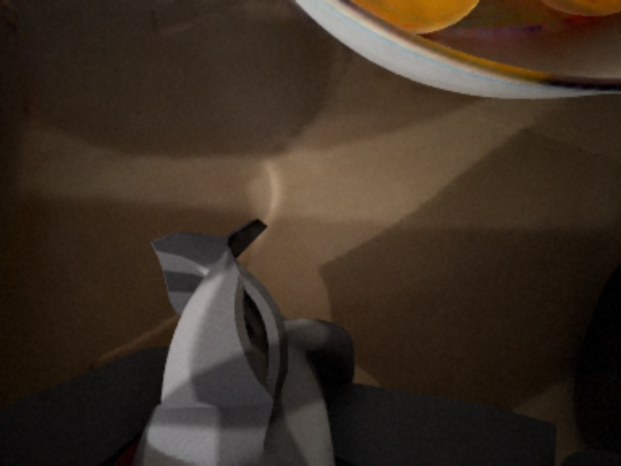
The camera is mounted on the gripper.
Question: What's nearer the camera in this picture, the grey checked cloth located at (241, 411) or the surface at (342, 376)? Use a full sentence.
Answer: Between the surface at (342, 376) and the grey checked cloth located at (241, 411), the nearer to the camera turns out to be the grey checked cloth located at (241, 411).

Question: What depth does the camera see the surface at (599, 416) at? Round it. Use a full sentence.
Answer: The distance between the lens and the surface at (599, 416) is 19 cm.

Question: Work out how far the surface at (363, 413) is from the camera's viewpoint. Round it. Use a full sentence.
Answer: Along the camera's viewing axis, the surface at (363, 413) is 12 cm out.

